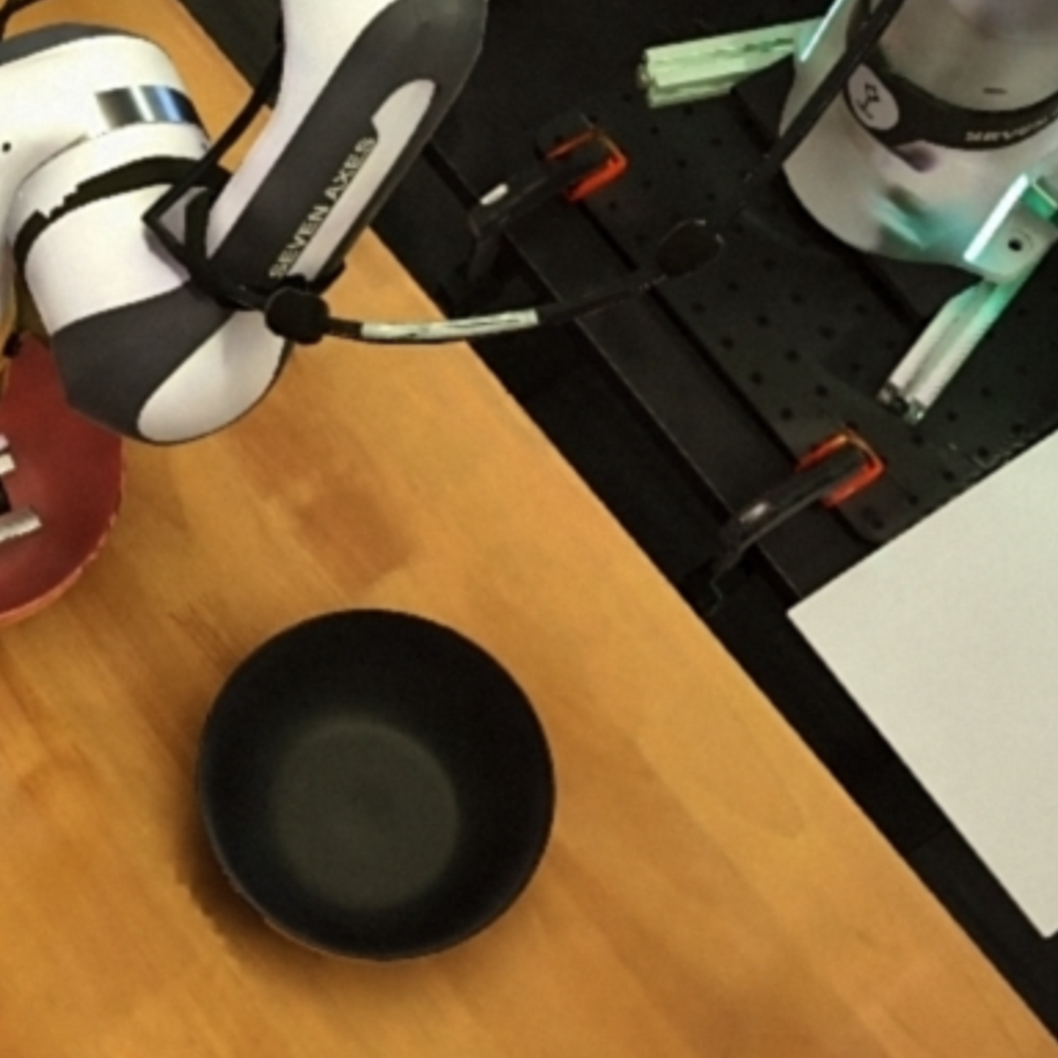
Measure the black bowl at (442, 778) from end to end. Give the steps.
Physical size ≈ 17.2 cm
Edges: (196, 785), (555, 785)
Size in pixels = 555 − 196 = 359 px
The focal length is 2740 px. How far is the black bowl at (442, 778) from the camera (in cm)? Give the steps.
Depth = focal length × physical size ÷ size in pixels = 2740 × 17.2 ÷ 359 = 131.3 cm
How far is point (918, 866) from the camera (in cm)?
210.4
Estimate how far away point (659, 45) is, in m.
1.610
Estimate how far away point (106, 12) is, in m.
1.571
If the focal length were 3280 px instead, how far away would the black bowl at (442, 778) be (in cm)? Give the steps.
Depth = focal length × physical size ÷ size in pixels = 3280 × 17.2 ÷ 359 = 157.1 cm
